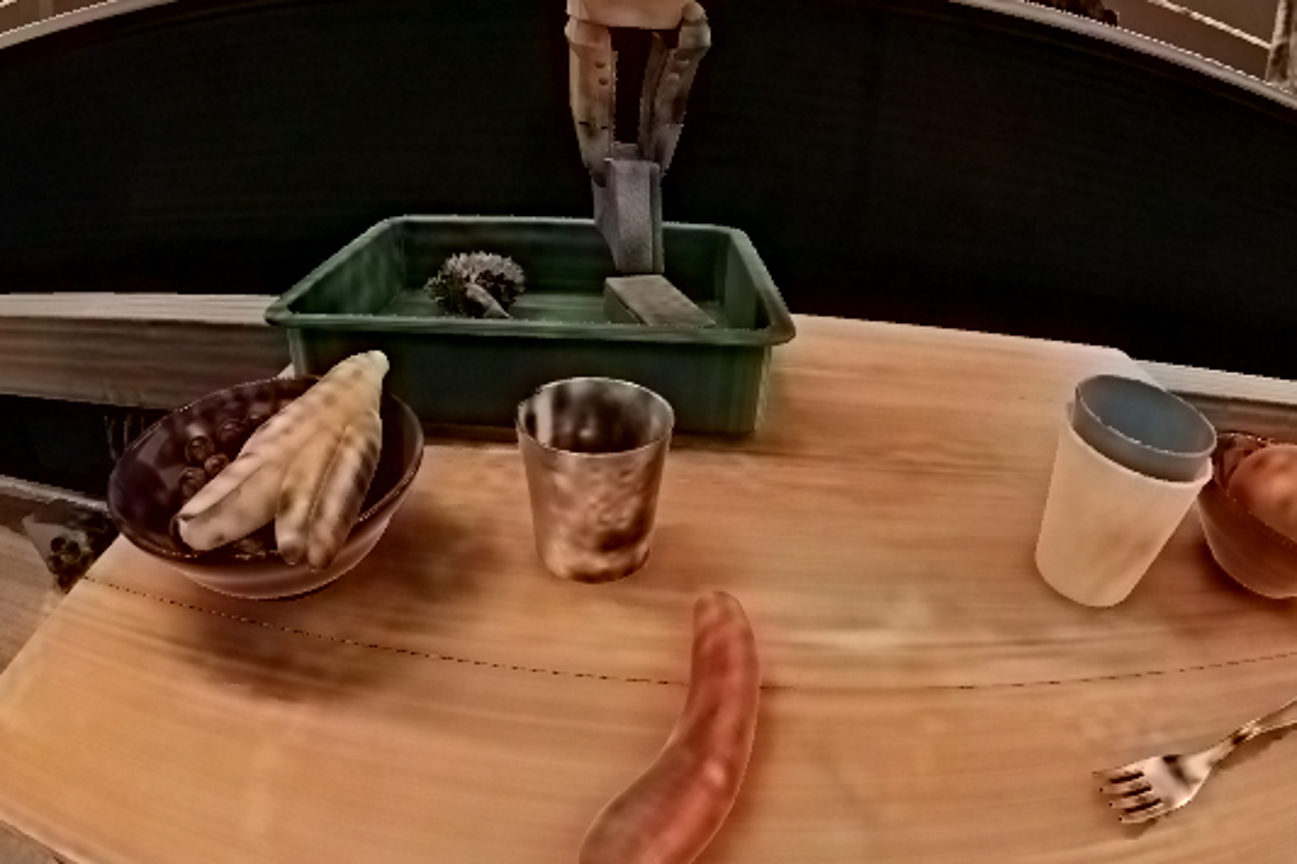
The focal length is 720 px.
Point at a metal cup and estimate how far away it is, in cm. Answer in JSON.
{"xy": [570, 463], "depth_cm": 29.8}
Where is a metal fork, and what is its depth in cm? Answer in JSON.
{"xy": [1196, 767], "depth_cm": 22.2}
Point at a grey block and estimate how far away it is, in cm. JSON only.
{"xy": [626, 198], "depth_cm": 40.6}
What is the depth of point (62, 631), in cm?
26.4
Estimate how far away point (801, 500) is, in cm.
41.1
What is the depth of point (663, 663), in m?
0.298
